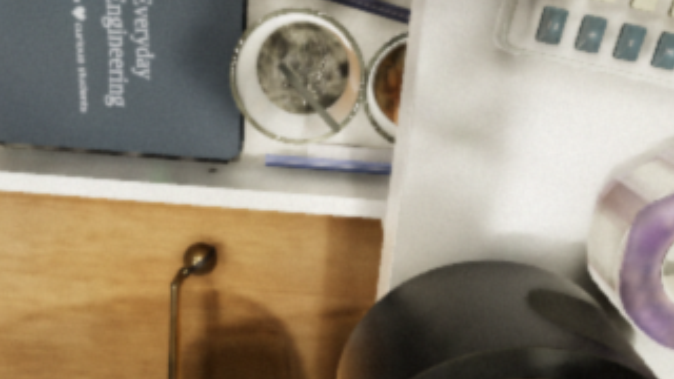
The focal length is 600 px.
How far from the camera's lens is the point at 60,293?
1.045 m

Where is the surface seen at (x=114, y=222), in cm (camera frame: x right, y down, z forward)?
(-37.1, 5.4, 100.0)

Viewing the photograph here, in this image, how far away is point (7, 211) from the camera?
99.7 cm

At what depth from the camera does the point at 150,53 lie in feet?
1.270

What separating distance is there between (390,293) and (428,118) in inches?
2.22

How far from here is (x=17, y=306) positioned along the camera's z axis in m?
1.055

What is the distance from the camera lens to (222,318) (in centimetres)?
105.6

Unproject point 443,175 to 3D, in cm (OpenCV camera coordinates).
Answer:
(3.2, -0.4, 17.9)

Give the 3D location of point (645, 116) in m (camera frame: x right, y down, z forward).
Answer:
(0.090, -0.021, 0.172)

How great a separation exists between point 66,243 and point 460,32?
990mm

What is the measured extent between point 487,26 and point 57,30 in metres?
0.317

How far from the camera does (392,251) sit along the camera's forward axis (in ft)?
0.620

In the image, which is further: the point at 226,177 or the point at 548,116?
the point at 226,177

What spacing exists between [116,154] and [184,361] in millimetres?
749

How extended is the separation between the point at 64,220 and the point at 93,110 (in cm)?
67.6

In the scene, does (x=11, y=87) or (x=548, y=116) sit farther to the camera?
(x=11, y=87)

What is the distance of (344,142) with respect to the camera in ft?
1.418

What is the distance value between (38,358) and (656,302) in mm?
1151

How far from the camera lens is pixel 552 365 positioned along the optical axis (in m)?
0.143

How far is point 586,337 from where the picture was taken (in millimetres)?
149
